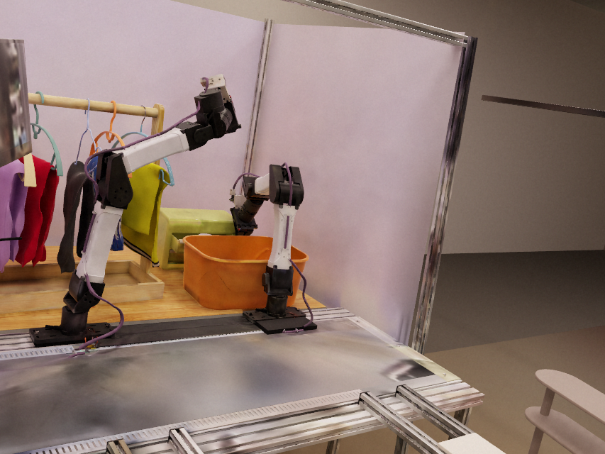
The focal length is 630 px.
Out of the spot at (255,255) and the cream hanger near (28,160), closest to the camera is the cream hanger near (28,160).
In camera coordinates, the green hanger near (55,148) has a depth of 157 cm.
The range from the camera to the spot at (293,300) is 207 cm.
Measured from the camera, the farther of the spot at (531,425) and the spot at (287,170) is the spot at (531,425).
The camera sees the spot at (4,290) at a depth of 176 cm.
